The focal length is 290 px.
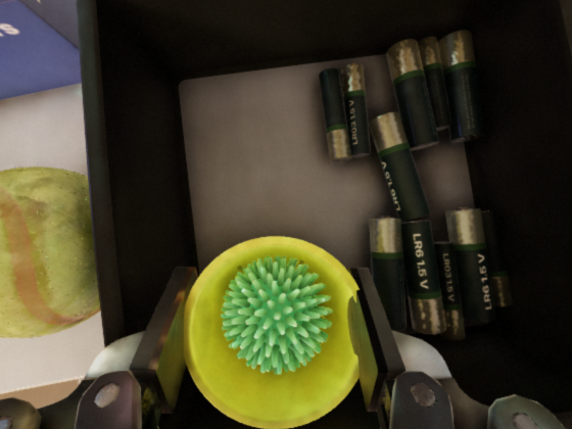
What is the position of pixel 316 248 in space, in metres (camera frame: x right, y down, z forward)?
(0.010, 0.011, 0.095)

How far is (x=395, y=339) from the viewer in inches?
3.27

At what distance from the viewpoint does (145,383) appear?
73mm

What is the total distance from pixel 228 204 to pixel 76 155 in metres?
0.083

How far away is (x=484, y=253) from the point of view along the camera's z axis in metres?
0.130

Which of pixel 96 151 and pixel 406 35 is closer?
pixel 96 151

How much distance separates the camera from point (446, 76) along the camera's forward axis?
136mm

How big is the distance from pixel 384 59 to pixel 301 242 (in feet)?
0.361

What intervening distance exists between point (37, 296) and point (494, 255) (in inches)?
6.94

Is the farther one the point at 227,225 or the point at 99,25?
the point at 227,225

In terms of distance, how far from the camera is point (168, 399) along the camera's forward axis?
0.262 ft

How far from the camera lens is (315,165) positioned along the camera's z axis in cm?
14.4

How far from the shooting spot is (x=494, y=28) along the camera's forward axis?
12.2 centimetres

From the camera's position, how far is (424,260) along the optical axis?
129mm

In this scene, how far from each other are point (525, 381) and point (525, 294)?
1.41 inches

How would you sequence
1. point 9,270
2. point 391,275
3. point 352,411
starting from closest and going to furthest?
1. point 9,270
2. point 352,411
3. point 391,275

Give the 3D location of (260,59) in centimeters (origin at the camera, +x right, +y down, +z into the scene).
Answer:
(-1.2, -7.7, 14.2)
